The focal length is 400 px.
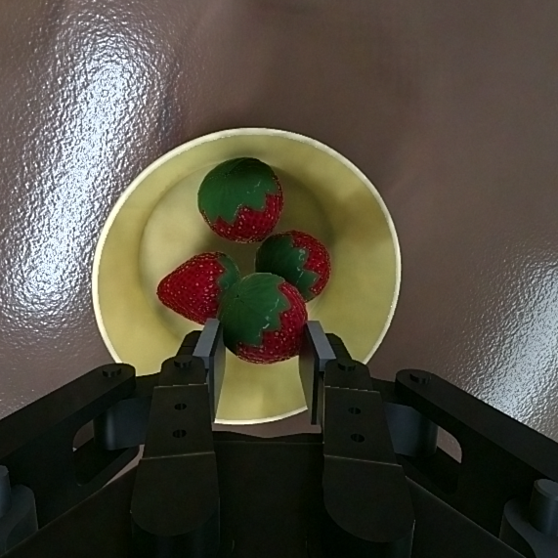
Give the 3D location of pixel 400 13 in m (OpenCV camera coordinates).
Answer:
(0.053, -0.118, 0.178)

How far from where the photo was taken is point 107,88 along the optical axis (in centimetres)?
16.0

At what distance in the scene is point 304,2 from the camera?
16.8 centimetres

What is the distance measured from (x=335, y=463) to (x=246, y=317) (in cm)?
7.9

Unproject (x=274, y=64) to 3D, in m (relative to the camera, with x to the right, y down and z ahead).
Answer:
(-0.002, -0.094, 0.172)

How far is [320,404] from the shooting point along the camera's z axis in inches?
4.70

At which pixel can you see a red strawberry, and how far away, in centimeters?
(249,310), 14.0 centimeters

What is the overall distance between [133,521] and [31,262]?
158 millimetres

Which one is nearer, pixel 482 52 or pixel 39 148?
pixel 39 148

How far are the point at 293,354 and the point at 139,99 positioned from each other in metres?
0.124

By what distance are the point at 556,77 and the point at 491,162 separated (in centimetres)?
5.0

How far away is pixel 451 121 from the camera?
0.655ft

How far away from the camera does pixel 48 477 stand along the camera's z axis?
3.20 inches

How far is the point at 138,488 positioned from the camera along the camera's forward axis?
0.056 meters

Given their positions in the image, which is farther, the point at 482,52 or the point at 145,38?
the point at 482,52

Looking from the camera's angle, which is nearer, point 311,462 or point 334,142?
point 311,462

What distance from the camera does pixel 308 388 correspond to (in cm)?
13.3

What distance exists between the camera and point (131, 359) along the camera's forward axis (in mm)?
154
